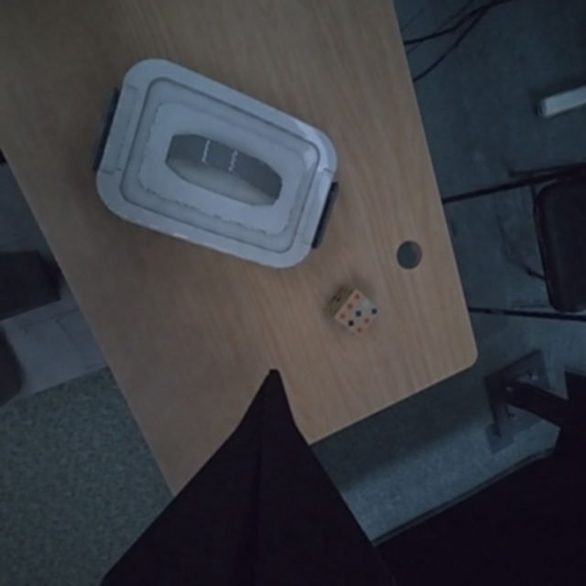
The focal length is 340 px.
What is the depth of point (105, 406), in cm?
107.0
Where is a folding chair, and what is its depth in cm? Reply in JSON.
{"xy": [556, 207], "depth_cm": 84.8}
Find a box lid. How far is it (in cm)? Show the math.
Location: (228, 147)
Edge pixels: (110, 128), (325, 200)
Size in pixels = sqrt((325 - 110)**2 + (200 - 128)**2) = 227 px
Actual size ~ 23.9 cm
Depth = focal length * actual size / size in pixels = 340 * 23.9 / 227 = 35.8 cm
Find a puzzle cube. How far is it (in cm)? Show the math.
Location: (352, 313)
Edge pixels: (334, 296), (370, 324)
Size in pixels = sqrt((370 - 334)**2 + (324 - 296)**2) = 46 px
Actual size ~ 7.4 cm
Depth = focal length * actual size / size in pixels = 340 * 7.4 / 46 = 54.7 cm
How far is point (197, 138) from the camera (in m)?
0.339
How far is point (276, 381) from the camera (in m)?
0.107
